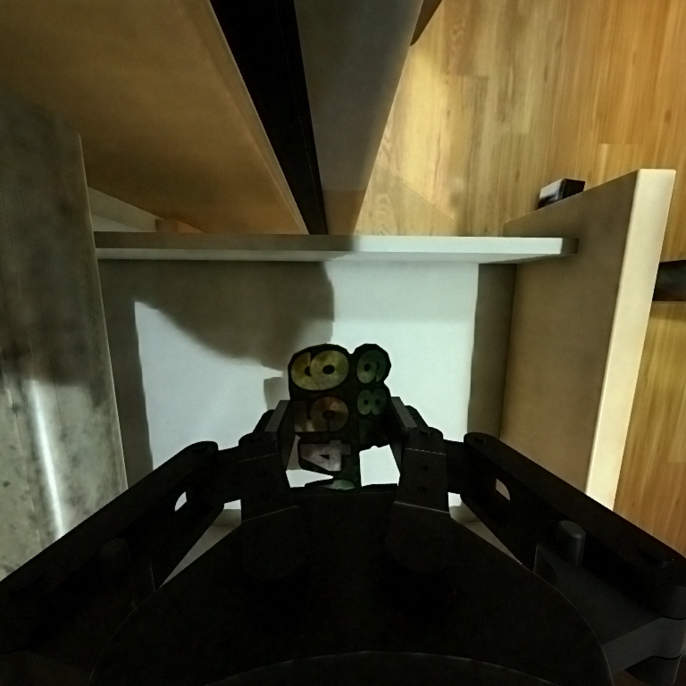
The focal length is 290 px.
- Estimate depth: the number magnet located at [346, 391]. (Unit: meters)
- 0.145 m or so.
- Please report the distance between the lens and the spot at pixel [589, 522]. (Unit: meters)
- Depth: 0.066 m.
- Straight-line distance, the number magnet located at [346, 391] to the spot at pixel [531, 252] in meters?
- Approximately 0.137 m.
